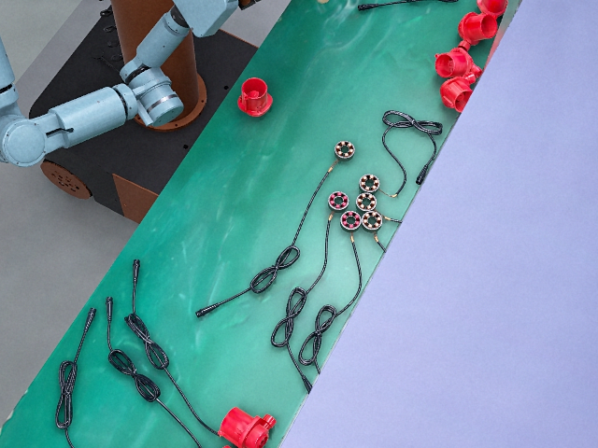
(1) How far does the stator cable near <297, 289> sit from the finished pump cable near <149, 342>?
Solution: Around 0.26 m
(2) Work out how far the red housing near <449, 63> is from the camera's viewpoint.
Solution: Around 1.84 m
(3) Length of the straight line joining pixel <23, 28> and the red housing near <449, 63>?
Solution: Around 1.44 m
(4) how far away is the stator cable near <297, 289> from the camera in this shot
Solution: Around 1.67 m
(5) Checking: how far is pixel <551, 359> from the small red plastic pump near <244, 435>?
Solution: Around 0.58 m
